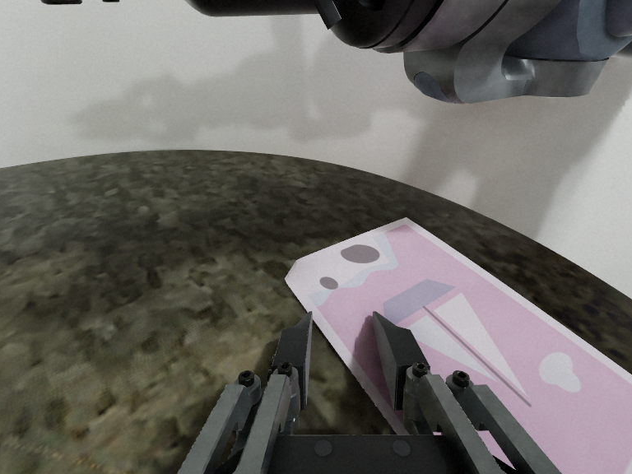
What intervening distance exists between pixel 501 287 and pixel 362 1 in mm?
185

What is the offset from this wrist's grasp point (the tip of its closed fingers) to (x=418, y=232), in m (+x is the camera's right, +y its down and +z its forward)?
(0.071, -0.050, 0.068)

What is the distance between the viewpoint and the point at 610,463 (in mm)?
112

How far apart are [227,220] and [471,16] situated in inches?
8.39

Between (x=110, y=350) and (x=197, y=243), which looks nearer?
(x=110, y=350)

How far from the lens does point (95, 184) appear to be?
0.29m

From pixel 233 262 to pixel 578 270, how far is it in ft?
0.85

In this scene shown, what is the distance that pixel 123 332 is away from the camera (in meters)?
0.16

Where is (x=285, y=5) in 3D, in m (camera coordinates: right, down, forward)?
(-0.008, -0.065, 0.080)

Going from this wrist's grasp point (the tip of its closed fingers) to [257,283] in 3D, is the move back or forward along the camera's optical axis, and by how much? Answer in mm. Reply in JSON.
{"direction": "forward", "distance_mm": 26}

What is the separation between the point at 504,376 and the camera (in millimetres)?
139

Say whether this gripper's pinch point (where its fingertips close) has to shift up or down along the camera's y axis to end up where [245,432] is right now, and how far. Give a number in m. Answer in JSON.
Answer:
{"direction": "down", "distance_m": 0.019}

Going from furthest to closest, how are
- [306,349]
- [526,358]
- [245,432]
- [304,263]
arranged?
[304,263] → [526,358] → [306,349] → [245,432]

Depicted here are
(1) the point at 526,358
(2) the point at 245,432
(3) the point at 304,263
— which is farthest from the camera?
(3) the point at 304,263

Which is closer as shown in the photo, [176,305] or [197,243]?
[176,305]

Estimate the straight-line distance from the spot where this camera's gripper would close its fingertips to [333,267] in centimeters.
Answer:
4.3

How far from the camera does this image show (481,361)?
14.5 cm

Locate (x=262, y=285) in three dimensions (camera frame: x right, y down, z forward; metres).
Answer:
(-0.036, 0.033, 0.190)

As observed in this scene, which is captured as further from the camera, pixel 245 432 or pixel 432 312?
pixel 432 312

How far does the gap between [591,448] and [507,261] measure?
0.12 m

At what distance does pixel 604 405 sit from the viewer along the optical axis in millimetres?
129

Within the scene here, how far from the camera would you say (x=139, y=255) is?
21.3 cm

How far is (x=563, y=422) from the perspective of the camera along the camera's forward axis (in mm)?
123

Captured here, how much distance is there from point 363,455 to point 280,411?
0.080 feet

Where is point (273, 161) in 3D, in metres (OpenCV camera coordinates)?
(-0.052, -0.092, 0.346)

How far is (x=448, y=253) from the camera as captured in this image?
0.698 ft

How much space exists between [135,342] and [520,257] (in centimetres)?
27.0
